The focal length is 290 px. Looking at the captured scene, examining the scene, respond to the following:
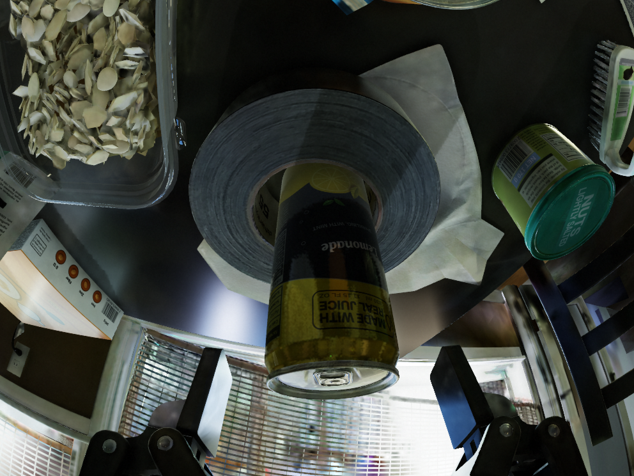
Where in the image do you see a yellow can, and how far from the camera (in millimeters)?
[318,245], 123 millimeters

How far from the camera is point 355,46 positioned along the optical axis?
140 mm

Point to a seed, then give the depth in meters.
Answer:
(107,75), 0.094 meters

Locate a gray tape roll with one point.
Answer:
[220, 178]

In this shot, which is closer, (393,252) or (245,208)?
(245,208)

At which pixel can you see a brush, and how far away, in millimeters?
(607, 134), 134 millimeters

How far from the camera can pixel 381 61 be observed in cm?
14.6

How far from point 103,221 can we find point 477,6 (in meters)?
0.324

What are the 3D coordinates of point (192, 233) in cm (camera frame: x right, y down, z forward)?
(-11.3, -0.4, 24.6)

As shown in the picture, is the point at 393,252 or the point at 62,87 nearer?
the point at 62,87

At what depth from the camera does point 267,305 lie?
1.101 feet

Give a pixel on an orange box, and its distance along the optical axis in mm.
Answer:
(36, 289), 240 mm

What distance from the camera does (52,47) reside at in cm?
8.5

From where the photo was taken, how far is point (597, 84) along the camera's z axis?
0.409 feet

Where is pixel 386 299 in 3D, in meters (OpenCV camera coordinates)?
(0.029, 0.026, 0.117)

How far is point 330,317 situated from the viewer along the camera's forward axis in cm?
9.8

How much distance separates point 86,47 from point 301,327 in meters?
0.181

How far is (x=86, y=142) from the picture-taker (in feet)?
0.383

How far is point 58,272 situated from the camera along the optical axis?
242 mm

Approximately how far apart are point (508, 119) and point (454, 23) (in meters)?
0.084

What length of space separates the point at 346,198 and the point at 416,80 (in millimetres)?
89

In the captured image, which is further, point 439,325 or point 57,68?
point 439,325

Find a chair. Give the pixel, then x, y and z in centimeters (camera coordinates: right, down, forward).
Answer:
[593,272], at (59.0, 7.4, 41.0)
